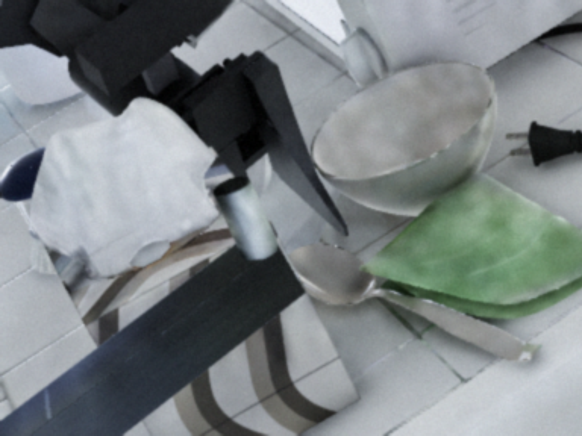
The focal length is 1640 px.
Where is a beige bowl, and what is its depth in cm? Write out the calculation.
Location: (422, 156)
Edges: (338, 189), (491, 77)
Apparent size = sqrt((491 - 338)^2 + (189 - 77)^2) = 190 px
Actual size: about 12.5 cm
Distance from the camera = focal length * actual size / apparent size = 1640 * 12.5 / 190 = 107.9 cm
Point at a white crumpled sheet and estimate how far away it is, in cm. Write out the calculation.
Location: (140, 203)
Edges: (33, 228), (212, 151)
Apparent size = sqrt((212 - 33)^2 + (228 - 151)^2) = 195 px
Actual size: about 10.4 cm
Distance from the camera = focal length * actual size / apparent size = 1640 * 10.4 / 195 = 87.5 cm
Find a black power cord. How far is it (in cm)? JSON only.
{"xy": [558, 146], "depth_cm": 103.8}
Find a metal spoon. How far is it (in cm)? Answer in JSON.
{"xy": [332, 274], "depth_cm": 102.7}
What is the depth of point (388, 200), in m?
1.014
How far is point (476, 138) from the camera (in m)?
1.005
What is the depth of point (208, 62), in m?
1.367
